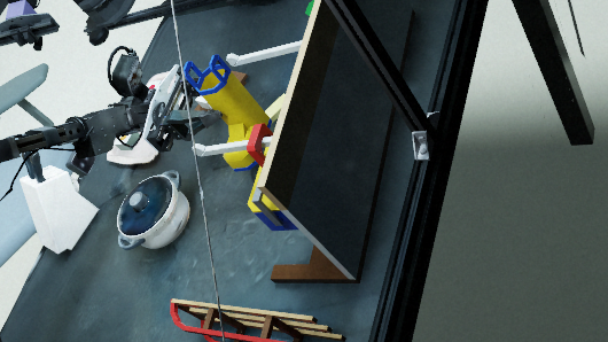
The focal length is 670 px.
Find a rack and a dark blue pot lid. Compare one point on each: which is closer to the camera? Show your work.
Rack: at (318, 188), depth ≈ 77.4 cm
Dark blue pot lid: at (156, 201), depth ≈ 105.4 cm
Comparison: 77.4 < 105.4
Answer: rack
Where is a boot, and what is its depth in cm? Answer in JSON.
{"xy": [213, 92], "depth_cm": 94.3}
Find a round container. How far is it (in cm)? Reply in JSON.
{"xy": [166, 222], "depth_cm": 104.5}
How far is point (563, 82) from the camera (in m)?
1.466
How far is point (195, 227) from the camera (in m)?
1.068
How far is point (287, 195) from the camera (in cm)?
72.1
